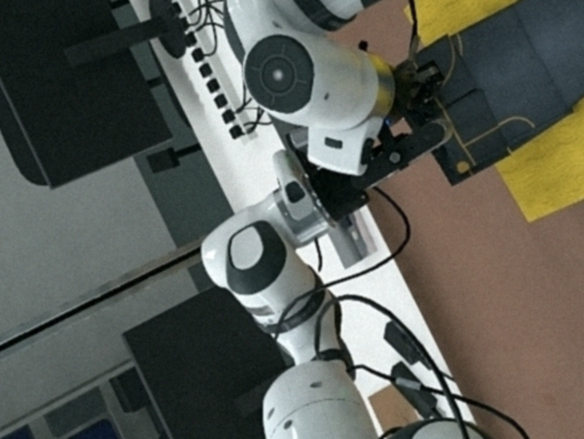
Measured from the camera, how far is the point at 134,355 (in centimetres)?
206.1

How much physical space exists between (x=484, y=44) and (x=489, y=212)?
0.434 meters

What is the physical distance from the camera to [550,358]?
1.433 metres

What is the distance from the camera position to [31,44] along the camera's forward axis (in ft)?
6.922

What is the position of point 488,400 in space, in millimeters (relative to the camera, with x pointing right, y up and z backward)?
(386, -354, -1664)

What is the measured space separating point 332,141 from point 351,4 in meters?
0.158

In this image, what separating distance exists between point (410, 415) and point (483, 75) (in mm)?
1155

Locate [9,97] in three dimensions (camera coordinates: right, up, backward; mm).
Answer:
(-717, 310, -2065)

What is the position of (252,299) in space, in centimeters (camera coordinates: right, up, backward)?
(-4.9, -9.8, -103.3)

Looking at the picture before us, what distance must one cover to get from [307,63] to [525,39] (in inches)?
15.98

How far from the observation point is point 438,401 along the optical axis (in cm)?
186.8

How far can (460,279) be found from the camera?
1560mm

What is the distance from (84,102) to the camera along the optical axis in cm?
213.3

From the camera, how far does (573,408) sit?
1.441 metres

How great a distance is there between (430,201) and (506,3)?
1.823 feet

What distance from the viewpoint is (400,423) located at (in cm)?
206.4

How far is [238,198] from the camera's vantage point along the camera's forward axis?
7.738ft
